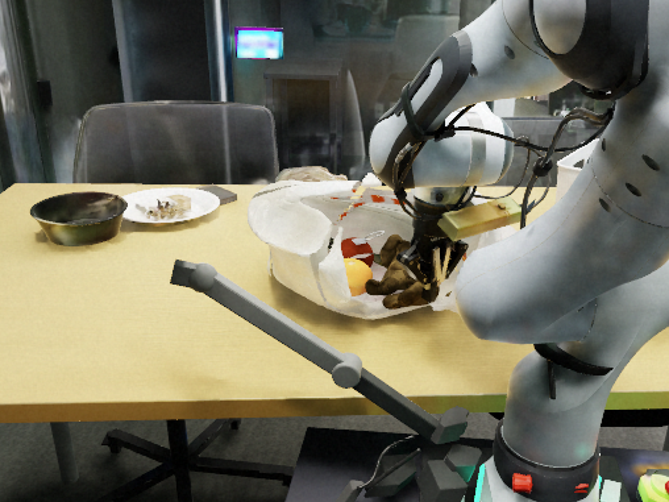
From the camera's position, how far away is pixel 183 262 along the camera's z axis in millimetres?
830

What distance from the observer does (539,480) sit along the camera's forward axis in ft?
2.442

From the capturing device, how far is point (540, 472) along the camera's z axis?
2.459 ft

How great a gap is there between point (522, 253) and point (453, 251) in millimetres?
425

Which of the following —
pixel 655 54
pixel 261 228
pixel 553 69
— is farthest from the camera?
pixel 261 228

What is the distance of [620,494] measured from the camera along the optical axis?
907mm

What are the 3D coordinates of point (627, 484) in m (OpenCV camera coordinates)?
(0.414, 0.331, 0.947)

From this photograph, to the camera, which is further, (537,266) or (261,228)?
(261,228)

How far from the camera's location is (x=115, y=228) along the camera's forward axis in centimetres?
144.1

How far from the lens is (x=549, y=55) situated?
1.661 feet

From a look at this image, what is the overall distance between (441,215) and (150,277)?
0.600m

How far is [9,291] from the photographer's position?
1.235 m

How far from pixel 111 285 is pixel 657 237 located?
96.5 cm

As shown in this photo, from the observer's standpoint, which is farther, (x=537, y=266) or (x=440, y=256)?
(x=440, y=256)

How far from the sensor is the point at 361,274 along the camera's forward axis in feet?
3.831

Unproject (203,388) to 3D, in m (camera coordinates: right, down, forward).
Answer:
(-0.177, 0.186, 0.962)

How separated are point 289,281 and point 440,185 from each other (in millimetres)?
370
